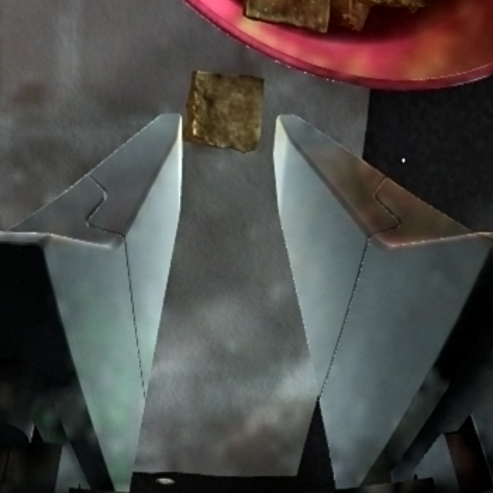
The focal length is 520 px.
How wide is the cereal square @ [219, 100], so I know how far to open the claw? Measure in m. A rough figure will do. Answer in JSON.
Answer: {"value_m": 0.02}
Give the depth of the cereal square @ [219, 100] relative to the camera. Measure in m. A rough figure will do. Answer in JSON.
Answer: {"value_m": 0.13}
